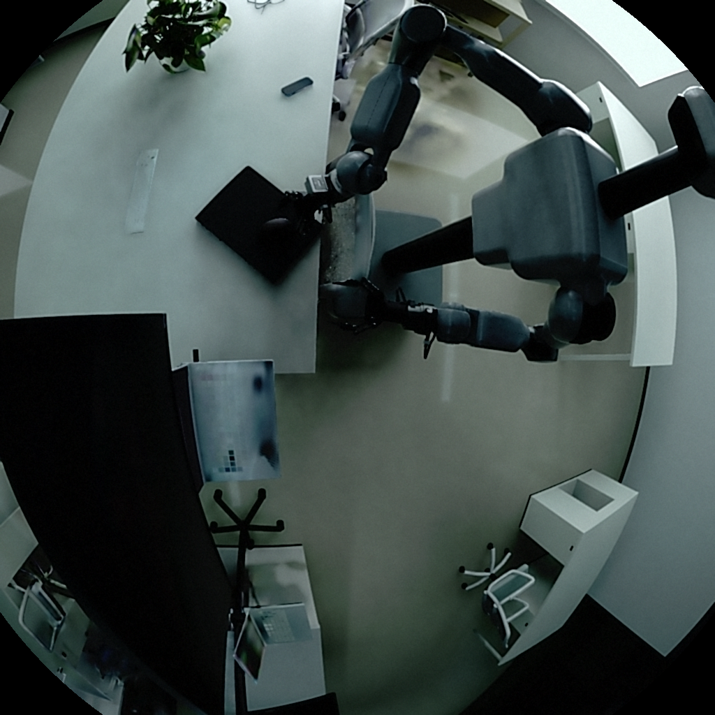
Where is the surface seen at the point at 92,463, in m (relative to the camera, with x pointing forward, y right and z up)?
(0.197, -0.252, -0.100)

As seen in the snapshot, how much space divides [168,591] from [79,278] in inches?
38.39

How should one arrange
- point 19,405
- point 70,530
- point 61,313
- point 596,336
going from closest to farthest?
1. point 19,405
2. point 70,530
3. point 596,336
4. point 61,313

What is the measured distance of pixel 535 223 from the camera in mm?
466

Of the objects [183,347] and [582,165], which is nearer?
[582,165]

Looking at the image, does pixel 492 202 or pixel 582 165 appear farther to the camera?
pixel 492 202

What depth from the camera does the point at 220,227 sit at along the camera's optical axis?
2.516ft

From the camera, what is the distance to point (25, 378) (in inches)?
4.85

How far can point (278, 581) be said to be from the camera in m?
1.44

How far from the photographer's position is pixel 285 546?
178.1 cm

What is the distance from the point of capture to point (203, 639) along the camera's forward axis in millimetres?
285

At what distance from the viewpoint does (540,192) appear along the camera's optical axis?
17.28 inches

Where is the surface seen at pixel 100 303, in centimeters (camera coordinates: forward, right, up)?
(71.7, -83.0, 17.5)

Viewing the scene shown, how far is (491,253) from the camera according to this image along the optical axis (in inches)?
25.18

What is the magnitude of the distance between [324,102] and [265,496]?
1.98m

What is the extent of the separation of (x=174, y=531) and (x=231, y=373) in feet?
1.52

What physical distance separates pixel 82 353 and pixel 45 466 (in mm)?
114

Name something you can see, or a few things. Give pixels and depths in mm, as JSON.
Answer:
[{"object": "green plant", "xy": [190, 57], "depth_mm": 541}]
